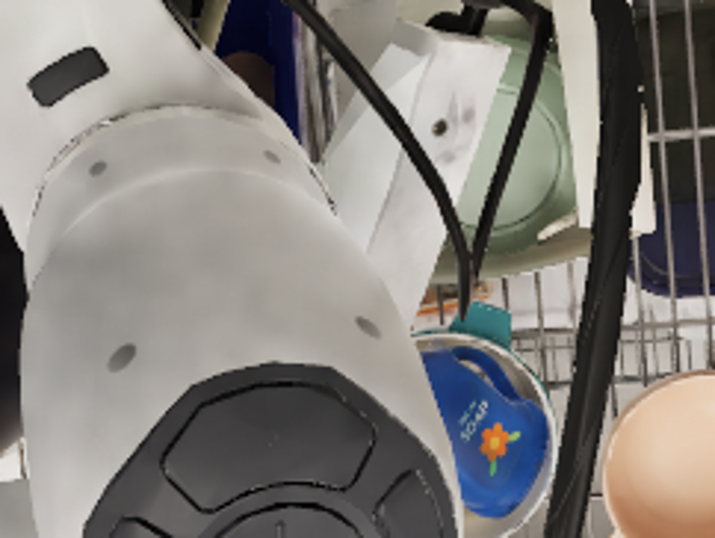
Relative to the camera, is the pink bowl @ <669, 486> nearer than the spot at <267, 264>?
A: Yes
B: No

B

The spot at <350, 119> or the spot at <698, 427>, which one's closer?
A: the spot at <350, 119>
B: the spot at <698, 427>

A

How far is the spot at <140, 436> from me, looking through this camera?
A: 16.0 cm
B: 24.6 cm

A

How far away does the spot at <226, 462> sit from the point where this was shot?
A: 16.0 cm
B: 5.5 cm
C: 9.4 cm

A

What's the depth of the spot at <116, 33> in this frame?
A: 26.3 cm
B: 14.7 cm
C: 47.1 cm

A

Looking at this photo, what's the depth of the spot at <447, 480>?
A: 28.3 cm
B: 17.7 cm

B

